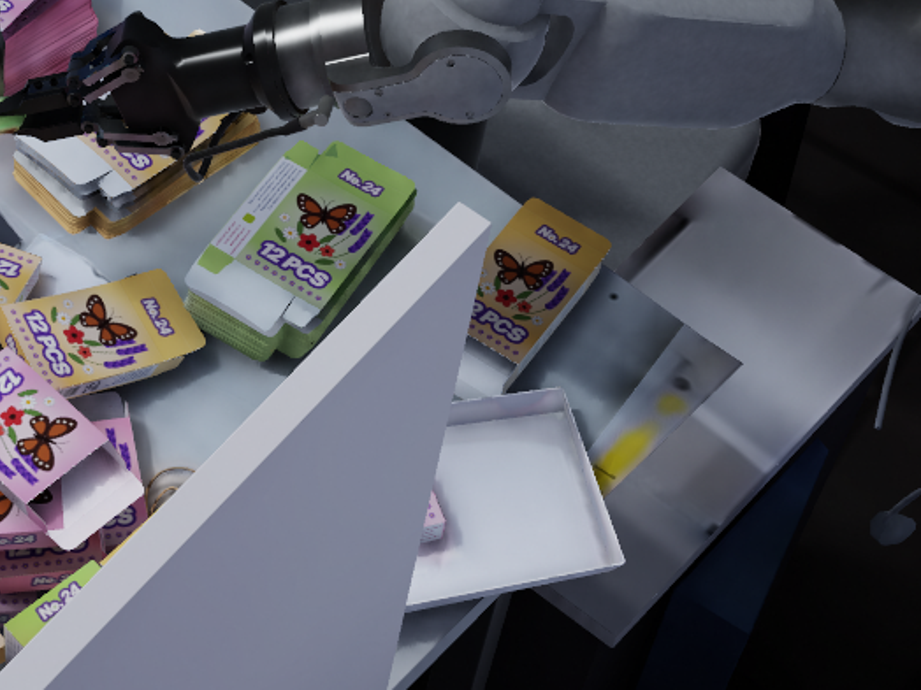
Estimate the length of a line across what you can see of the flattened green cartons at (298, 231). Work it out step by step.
Real span ≈ 8.5 cm
Edges: (249, 194), (350, 271)
Apparent span = √((350 − 249)² + (271 − 194)²) = 127 px
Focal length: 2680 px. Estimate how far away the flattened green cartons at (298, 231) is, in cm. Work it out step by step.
Distance = focal length × real span ÷ apparent span = 2680 × 8.5 ÷ 127 = 179.4 cm
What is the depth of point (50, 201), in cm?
176.7
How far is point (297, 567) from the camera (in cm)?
120.0
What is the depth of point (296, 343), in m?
1.697
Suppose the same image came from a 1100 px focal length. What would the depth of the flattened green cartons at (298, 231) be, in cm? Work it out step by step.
Distance = focal length × real span ÷ apparent span = 1100 × 8.5 ÷ 127 = 73.6 cm
